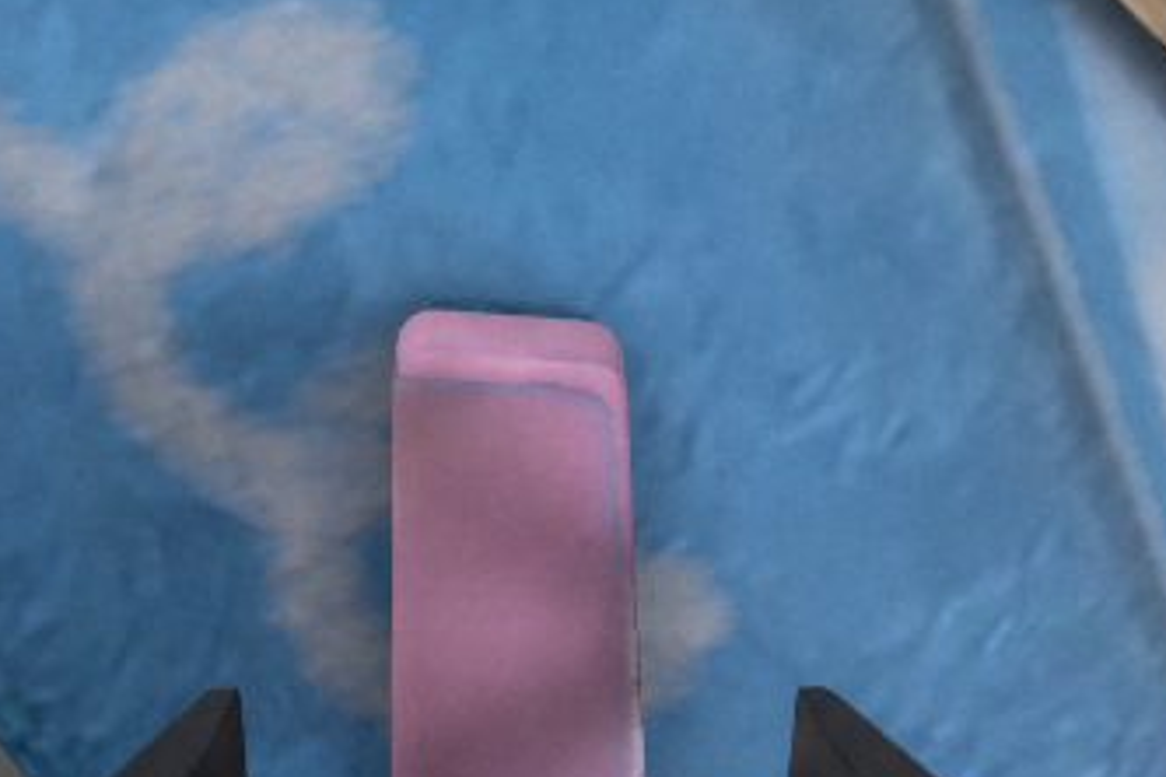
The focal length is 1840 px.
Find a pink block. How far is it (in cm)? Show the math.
Position in the image: (512, 421)
Edges: (392, 581), (636, 581)
Apparent span = 636 - 392 = 244 px
Actual span ~ 2.4 cm
Depth = focal length * actual span / apparent span = 1840 * 2.4 / 244 = 18.1 cm
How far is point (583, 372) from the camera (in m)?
0.169
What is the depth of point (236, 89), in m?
0.170
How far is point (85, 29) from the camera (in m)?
0.167
